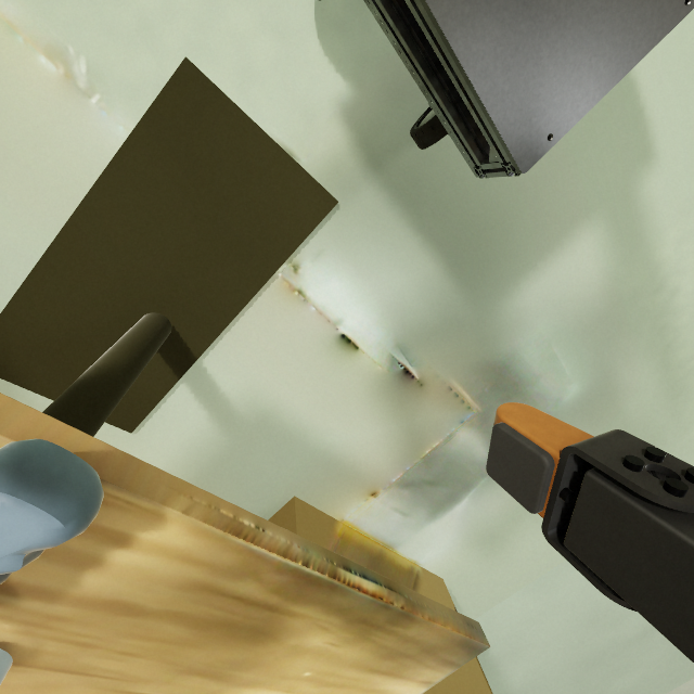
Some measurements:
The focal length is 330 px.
The range from the camera to the surface at (569, 477) is 0.09 metres.
The camera sees the surface at (620, 565) at a depth of 0.08 metres.
Ranking the surface at (549, 464) and the surface at (669, 575) by depth, the farther comes out as the surface at (549, 464).
Between the surface at (555, 16) and the surface at (637, 548), the more distant from the lens is the surface at (555, 16).
From the lens, the surface at (594, 581) is about 0.09 metres away.
The distance from the surface at (669, 575) to the surface at (594, 581) is 0.02 metres.
